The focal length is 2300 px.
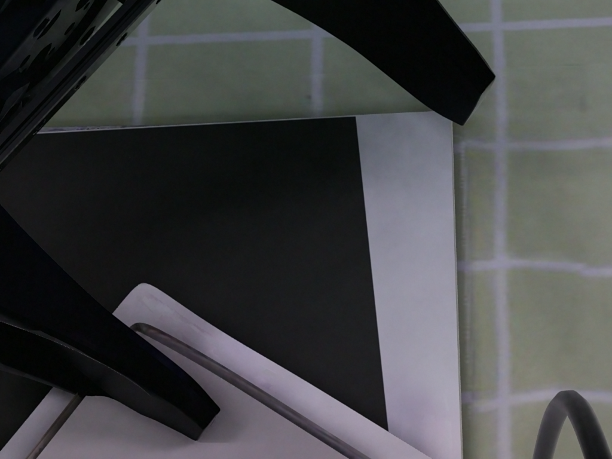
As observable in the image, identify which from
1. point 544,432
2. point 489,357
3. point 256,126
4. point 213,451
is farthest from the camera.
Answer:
point 256,126

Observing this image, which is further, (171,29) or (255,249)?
(171,29)

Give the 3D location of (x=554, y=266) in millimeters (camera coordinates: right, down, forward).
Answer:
(62, 9, 569)

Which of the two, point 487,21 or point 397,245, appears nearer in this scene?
point 397,245

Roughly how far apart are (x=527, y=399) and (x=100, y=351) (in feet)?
0.375

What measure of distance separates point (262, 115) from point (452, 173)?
58 mm

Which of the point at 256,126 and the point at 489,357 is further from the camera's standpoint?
the point at 256,126

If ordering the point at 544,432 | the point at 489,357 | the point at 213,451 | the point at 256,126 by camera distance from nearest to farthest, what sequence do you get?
the point at 544,432 < the point at 213,451 < the point at 489,357 < the point at 256,126

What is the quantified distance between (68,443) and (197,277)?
0.076 metres

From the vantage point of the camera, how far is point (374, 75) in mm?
610

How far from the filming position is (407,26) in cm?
53.8

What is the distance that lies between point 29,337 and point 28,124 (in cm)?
4.8

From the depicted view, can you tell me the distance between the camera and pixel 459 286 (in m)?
0.569

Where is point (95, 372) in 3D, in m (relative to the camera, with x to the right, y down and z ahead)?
(-0.046, 0.031, 0.505)

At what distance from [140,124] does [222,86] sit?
2.4cm

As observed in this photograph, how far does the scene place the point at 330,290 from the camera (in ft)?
1.845

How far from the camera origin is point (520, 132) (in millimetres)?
594

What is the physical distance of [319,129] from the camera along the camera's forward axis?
59.1 cm

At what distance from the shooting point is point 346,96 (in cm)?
60.7

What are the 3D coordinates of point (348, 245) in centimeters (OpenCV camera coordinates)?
(1.0, 0.4, 56.9)

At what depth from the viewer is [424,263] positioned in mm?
564

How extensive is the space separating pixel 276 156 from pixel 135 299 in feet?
0.227

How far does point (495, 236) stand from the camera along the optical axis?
0.576 meters
